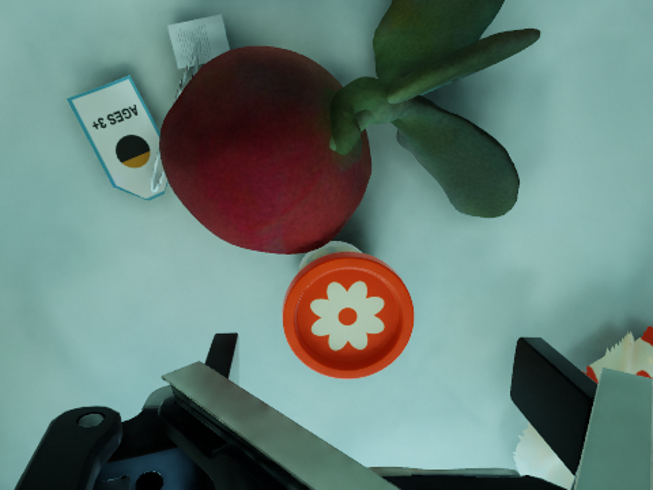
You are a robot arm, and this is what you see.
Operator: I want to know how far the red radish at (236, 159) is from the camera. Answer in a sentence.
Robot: The photo places the red radish at (236, 159) at a depth of 6.6 inches.
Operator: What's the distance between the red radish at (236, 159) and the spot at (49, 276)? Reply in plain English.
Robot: Straight-line distance, the red radish at (236, 159) to the spot at (49, 276): 5.4 inches.
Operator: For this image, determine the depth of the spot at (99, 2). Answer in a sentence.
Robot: The estimated depth of the spot at (99, 2) from the camera is 8.4 inches.
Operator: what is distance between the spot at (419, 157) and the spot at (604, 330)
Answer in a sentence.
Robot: The spot at (419, 157) and the spot at (604, 330) sit about 5.5 inches from each other.
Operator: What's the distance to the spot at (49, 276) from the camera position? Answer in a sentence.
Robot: The spot at (49, 276) sits 9.5 inches from the camera.
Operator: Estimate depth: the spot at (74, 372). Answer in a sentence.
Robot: The spot at (74, 372) sits 10.0 inches from the camera.
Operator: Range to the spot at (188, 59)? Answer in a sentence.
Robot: Looking through the camera, the spot at (188, 59) is about 8.6 inches away.
